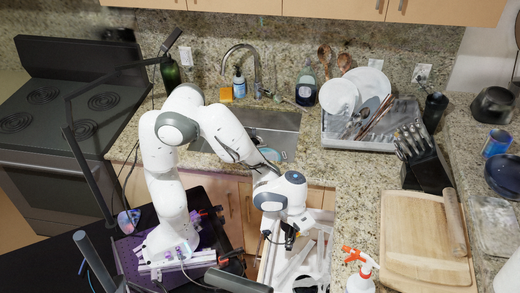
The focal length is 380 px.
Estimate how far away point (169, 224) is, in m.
1.342
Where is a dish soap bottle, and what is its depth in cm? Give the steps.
Location: (306, 88)
Endpoints: (295, 86), (317, 86)
Apparent size = 317 - 295 = 22 px
Actual size: about 11.1 cm
Depth = focal length * actual size / apparent size = 380 * 11.1 / 22 = 191.7 cm
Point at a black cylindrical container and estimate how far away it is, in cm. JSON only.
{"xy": [431, 107], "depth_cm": 171.4}
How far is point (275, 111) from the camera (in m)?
2.051
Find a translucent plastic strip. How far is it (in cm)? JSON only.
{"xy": [319, 271], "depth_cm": 146.8}
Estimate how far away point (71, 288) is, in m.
1.438
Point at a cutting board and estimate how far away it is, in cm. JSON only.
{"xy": [427, 258], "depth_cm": 132.6}
